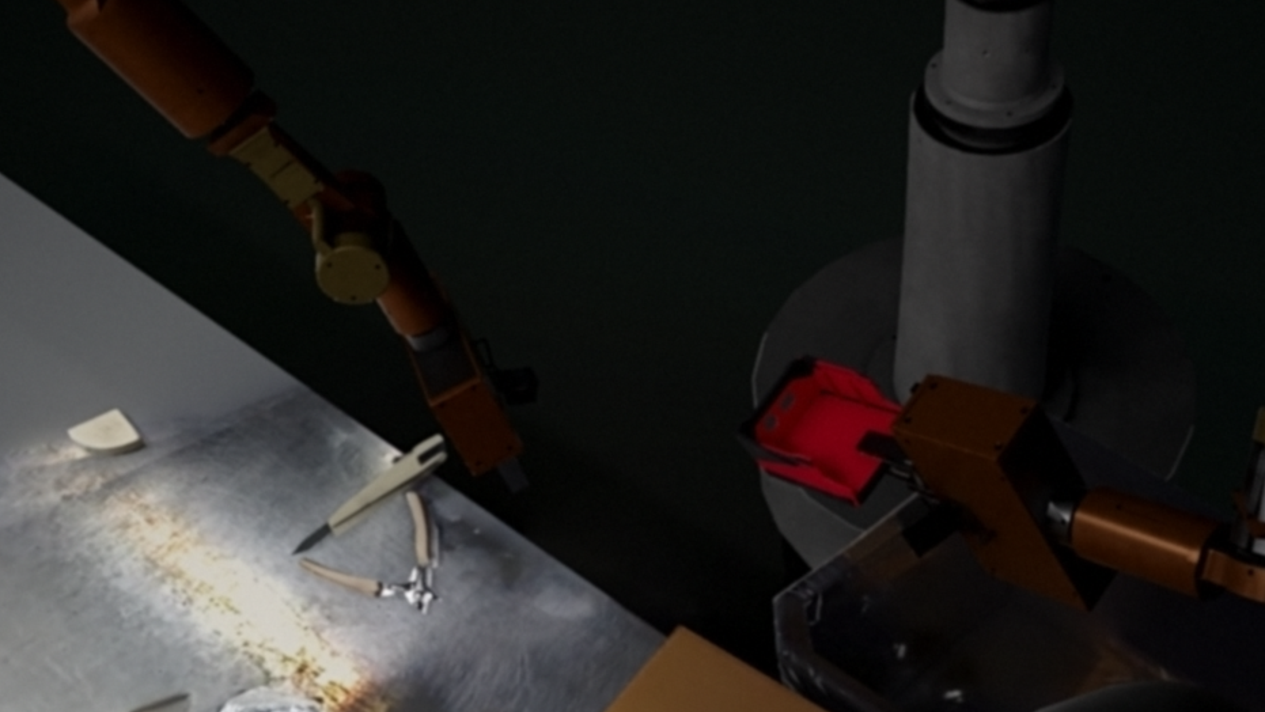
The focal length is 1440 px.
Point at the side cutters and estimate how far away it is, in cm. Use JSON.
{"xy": [428, 559], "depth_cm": 121.7}
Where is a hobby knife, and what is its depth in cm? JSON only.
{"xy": [425, 461], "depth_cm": 128.4}
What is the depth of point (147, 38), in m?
0.850
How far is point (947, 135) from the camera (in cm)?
142.8
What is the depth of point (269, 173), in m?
0.945
